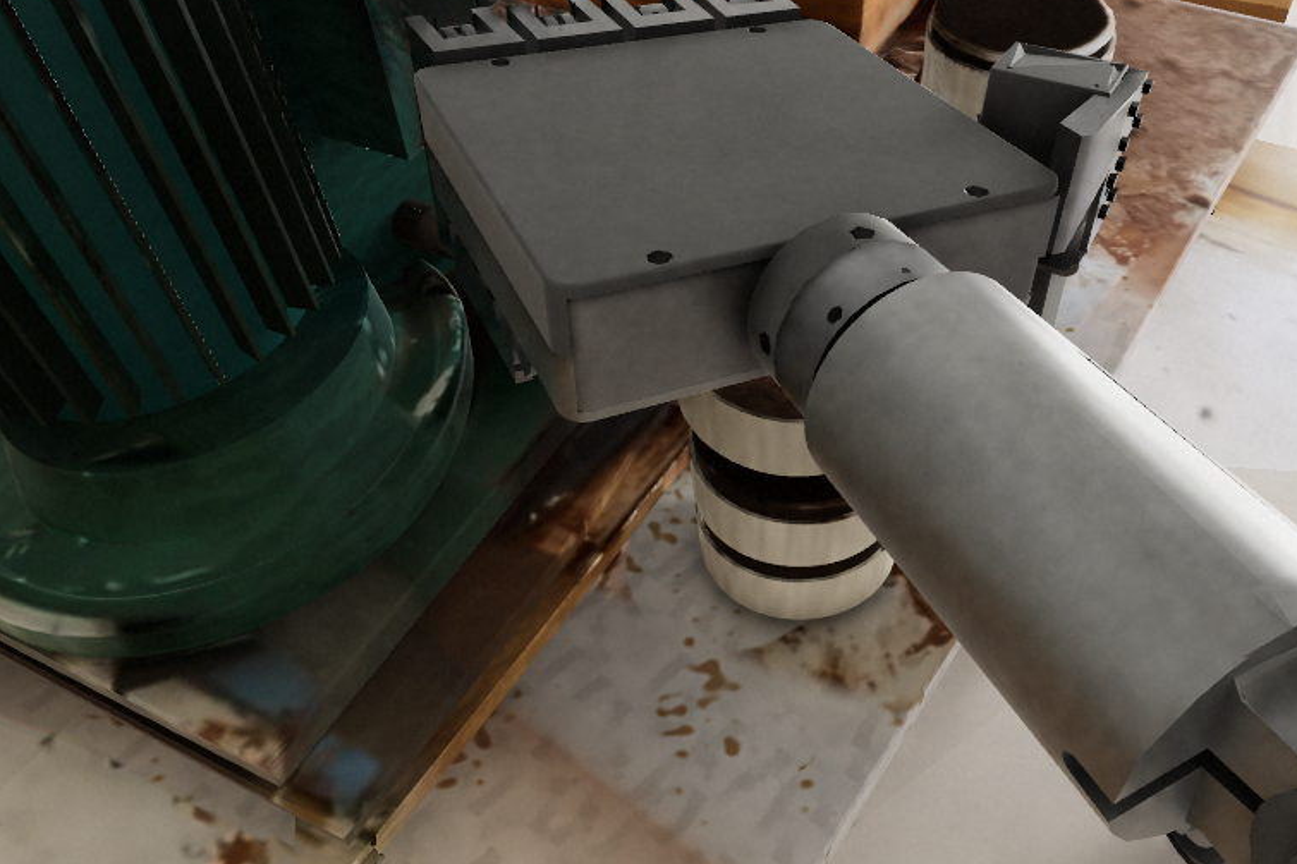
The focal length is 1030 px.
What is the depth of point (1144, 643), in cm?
13.6
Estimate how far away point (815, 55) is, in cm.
29.2
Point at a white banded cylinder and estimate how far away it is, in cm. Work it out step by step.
Position in the image: (779, 584)
Opposite edges: (702, 555), (877, 588)
Span in pixels = sqrt((877 - 702)^2 + (588 - 555)^2) = 178 px
Real span: about 8.1 cm
Distance from the camera = focal length * real span / span in pixels = 1030 * 8.1 / 178 = 46.9 cm
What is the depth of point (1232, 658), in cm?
13.0
